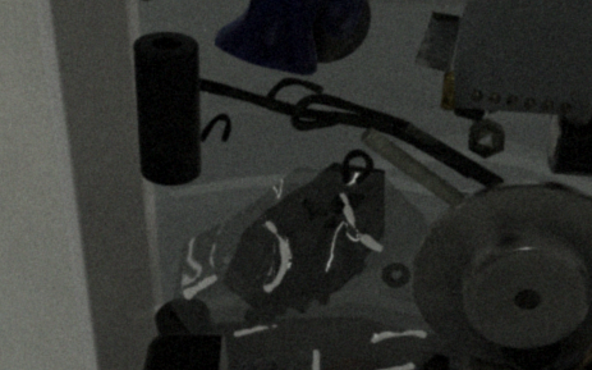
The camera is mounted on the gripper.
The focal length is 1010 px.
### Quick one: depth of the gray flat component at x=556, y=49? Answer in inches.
approximately 6.7 inches

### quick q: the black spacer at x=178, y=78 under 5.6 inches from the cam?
nope

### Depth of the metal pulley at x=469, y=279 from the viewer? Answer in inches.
approximately 7.6 inches

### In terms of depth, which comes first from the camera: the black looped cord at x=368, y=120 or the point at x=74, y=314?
the black looped cord at x=368, y=120

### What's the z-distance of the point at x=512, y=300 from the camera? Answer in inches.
approximately 7.7 inches

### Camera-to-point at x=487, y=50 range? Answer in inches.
approximately 6.8 inches

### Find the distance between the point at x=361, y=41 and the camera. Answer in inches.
approximately 7.4 inches

